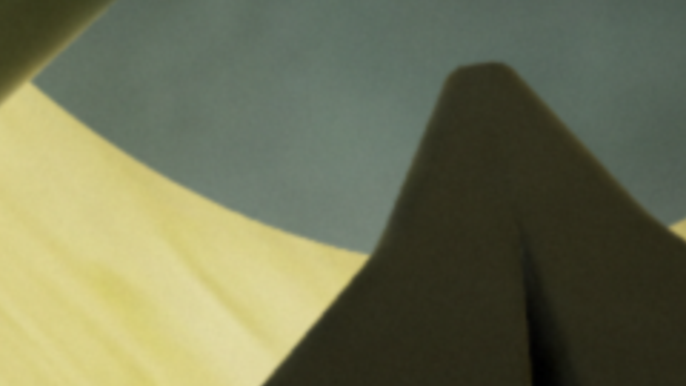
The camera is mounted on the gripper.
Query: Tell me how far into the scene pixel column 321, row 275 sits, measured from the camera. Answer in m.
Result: 0.22 metres.
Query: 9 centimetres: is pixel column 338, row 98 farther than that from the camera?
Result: Yep.
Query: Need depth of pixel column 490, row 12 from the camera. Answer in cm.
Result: 17 centimetres.
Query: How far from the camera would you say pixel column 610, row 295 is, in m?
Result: 0.07 metres.
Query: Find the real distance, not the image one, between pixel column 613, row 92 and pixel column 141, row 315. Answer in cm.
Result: 11 centimetres.
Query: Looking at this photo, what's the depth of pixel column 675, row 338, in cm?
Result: 7 centimetres.
